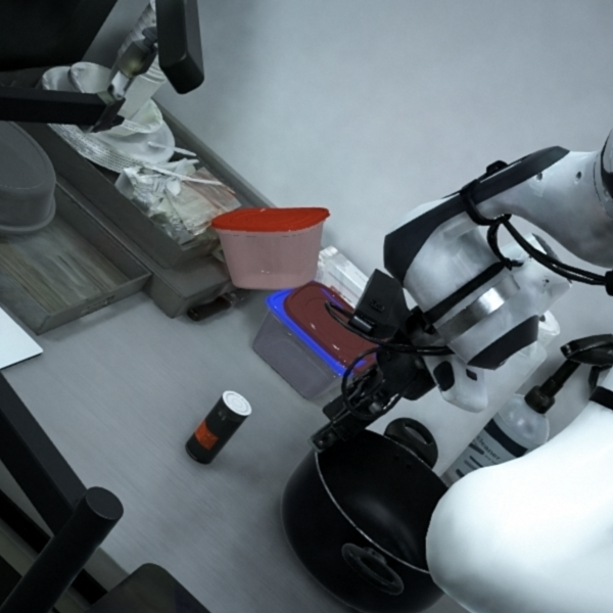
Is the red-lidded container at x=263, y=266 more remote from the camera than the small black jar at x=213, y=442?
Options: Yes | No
Yes
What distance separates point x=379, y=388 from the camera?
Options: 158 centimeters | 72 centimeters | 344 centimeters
158 centimeters
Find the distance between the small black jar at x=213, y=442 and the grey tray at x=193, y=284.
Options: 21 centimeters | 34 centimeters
34 centimeters
